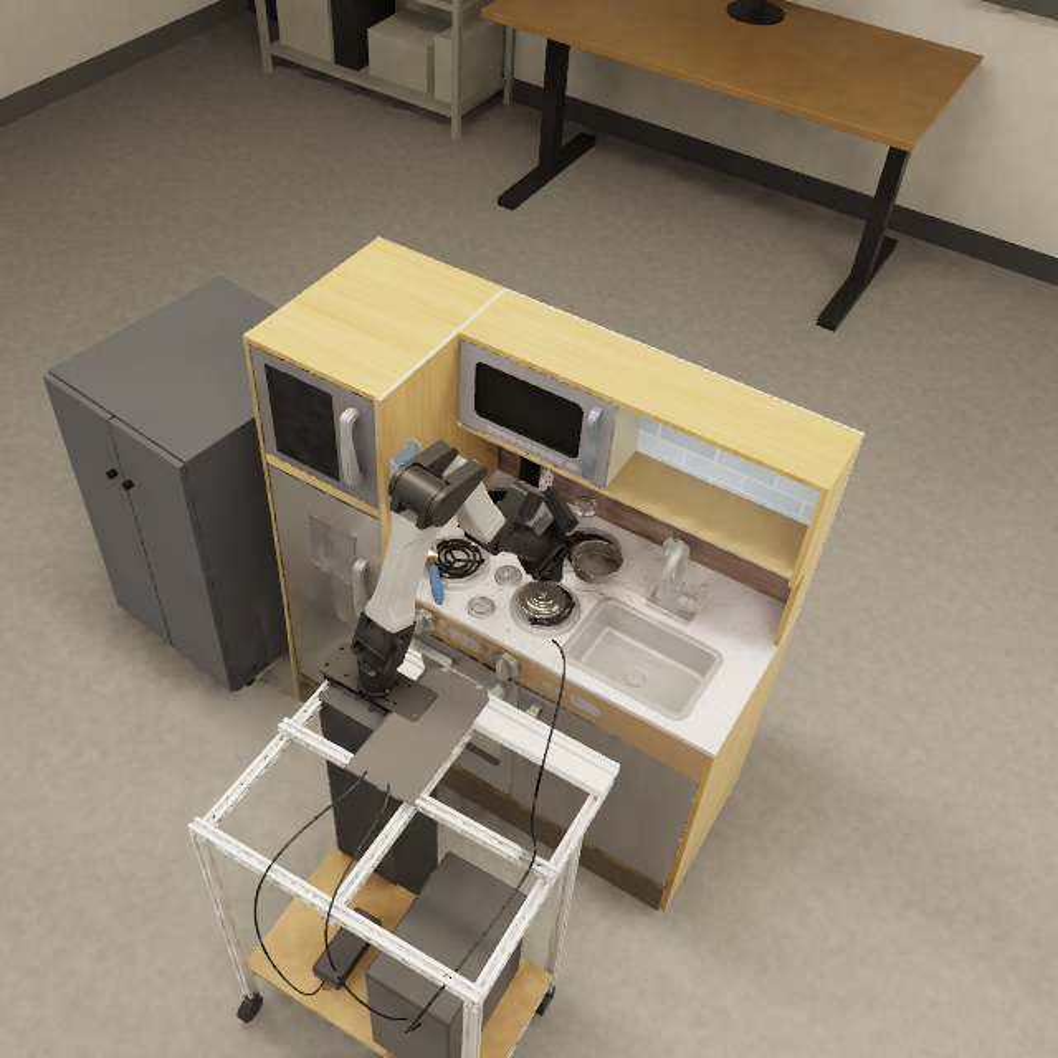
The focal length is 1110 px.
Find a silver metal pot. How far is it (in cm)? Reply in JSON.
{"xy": [589, 554], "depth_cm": 215.2}
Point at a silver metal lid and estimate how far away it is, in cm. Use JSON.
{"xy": [549, 600], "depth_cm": 207.2}
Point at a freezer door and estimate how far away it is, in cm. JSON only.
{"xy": [331, 442], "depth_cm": 194.8}
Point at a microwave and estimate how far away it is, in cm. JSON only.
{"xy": [579, 425], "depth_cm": 193.2}
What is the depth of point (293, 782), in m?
2.508
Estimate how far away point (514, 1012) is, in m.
2.019
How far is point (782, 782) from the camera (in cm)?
258.0
